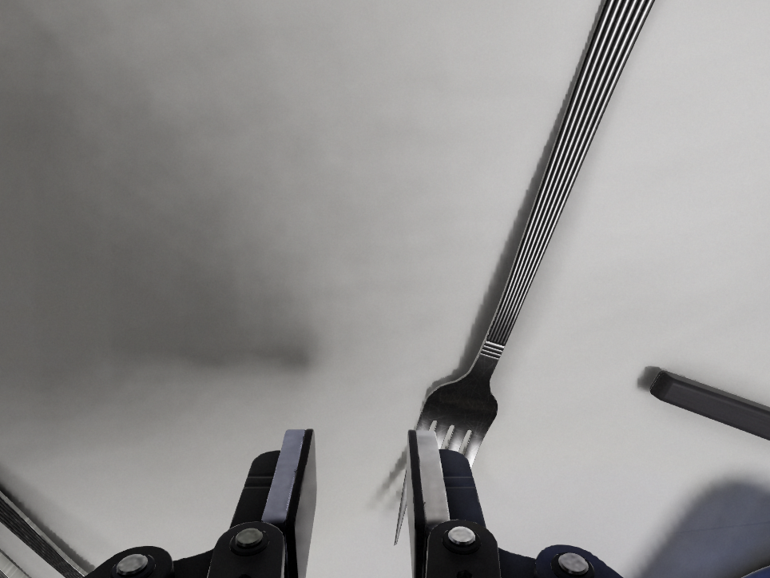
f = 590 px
Q1. Relative to the gripper, how far over to the left or right is the silver fork near x=628, y=9? Give it in cm.
A1. right 7.4

Q2. Check: pixel x=271, y=153 lies to the left of the end effector? (yes/no)
A2. yes

Q3. What is the lateral distance, with direction, from the gripper tips to pixel x=648, y=285? Give it in cm.
A3. right 9.4

Q4. Teleop question: on the wrist feed, do I drive up or down to aim at the silver fork near x=628, y=9?
A4. up

